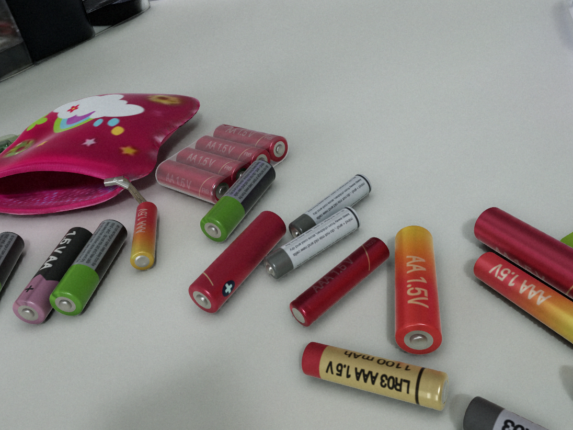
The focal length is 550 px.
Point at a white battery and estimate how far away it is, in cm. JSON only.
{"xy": [334, 226], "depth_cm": 22.2}
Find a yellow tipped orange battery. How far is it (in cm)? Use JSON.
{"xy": [412, 334], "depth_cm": 16.6}
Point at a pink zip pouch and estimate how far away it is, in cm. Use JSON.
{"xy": [49, 168], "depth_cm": 28.4}
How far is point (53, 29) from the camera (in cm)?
62.9
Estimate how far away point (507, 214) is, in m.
0.196
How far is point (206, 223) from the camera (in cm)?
24.2
